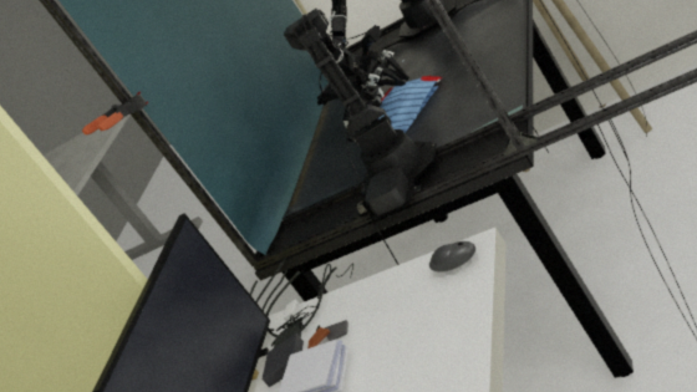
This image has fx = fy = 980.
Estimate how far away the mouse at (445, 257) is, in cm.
198.0
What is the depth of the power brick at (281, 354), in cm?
224.2
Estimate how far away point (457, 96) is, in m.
2.620
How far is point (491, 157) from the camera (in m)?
2.261
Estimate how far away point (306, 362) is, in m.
2.028
